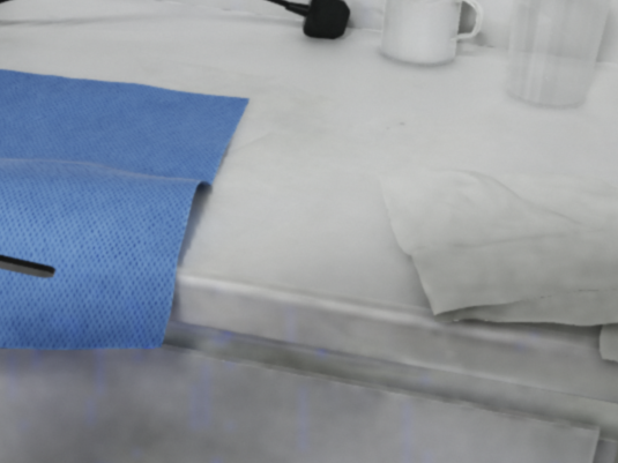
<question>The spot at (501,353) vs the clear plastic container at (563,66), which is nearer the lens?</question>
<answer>The spot at (501,353)</answer>
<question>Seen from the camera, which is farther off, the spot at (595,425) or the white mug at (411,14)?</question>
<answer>The white mug at (411,14)</answer>
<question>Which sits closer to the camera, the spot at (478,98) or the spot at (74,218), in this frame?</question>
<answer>The spot at (74,218)</answer>
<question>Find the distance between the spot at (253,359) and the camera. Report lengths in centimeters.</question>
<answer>74.6 cm</answer>
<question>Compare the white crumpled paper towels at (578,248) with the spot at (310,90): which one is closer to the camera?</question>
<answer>The white crumpled paper towels at (578,248)</answer>
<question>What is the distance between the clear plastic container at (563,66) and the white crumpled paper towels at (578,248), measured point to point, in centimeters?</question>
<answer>32.2 cm</answer>
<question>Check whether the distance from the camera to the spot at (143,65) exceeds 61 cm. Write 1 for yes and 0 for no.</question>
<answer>1</answer>
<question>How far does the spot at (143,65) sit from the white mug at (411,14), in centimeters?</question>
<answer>27.2 cm</answer>
